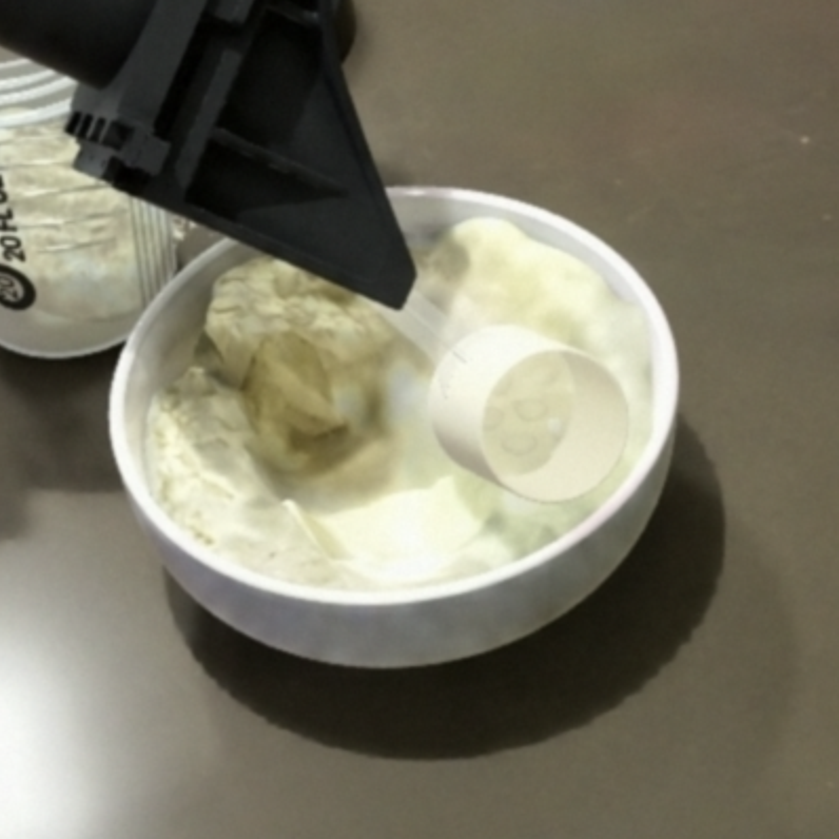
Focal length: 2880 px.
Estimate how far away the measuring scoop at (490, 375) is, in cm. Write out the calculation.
Real size ≈ 4.3 cm
Opposite edges: (454, 463), (512, 325)
Apparent size = √((512 - 454)² + (463 - 325)²) = 150 px
Depth = focal length · real size / apparent size = 2880 · 4.3 / 150 = 82.6 cm
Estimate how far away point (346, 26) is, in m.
1.031
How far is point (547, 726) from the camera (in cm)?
83.3
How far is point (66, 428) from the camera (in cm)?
92.3
